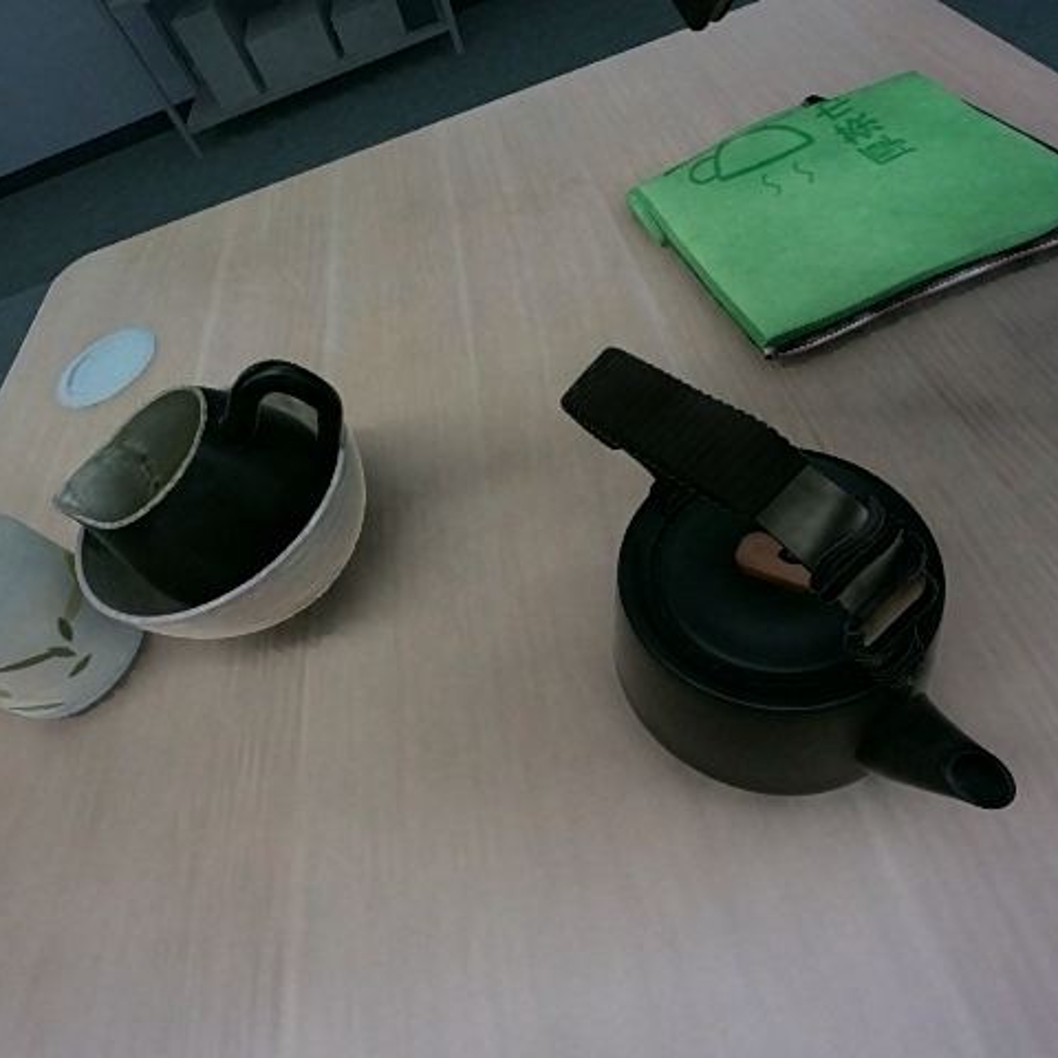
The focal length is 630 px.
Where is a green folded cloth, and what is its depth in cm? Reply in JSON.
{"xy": [911, 197], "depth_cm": 29.5}
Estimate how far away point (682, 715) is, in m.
0.166
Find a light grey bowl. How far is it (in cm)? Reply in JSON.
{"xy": [287, 596], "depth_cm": 22.9}
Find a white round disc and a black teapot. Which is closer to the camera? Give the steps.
White round disc: at (124, 358), depth ≈ 43.3 cm
Black teapot: at (884, 558), depth ≈ 9.2 cm
Compare the depths: 9.2 < 43.3
Closer: black teapot
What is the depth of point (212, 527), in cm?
21.8
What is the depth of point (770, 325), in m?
0.276
